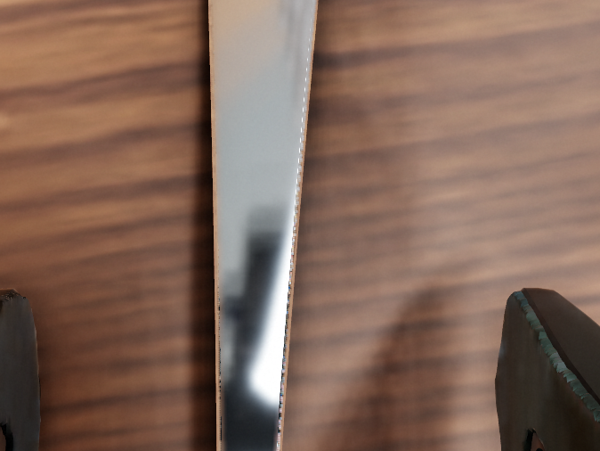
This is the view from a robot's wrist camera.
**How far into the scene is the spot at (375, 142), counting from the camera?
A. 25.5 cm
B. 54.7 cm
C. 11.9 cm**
C. 11.9 cm

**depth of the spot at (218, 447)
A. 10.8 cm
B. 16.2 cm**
A. 10.8 cm

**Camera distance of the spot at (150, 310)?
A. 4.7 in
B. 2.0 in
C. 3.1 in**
A. 4.7 in

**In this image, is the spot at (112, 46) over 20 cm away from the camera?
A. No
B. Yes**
A. No

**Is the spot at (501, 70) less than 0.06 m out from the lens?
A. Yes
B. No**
B. No

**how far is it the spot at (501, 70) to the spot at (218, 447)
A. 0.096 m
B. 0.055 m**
B. 0.055 m

